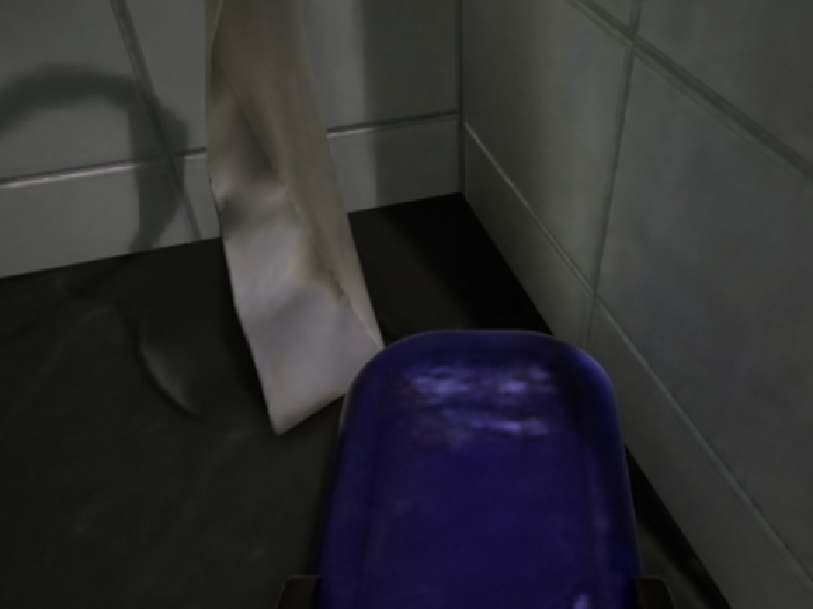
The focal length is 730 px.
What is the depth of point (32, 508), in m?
0.201
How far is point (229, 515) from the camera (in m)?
0.201
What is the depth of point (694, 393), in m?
0.178
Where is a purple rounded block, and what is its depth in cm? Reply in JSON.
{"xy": [447, 583], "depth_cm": 14.3}
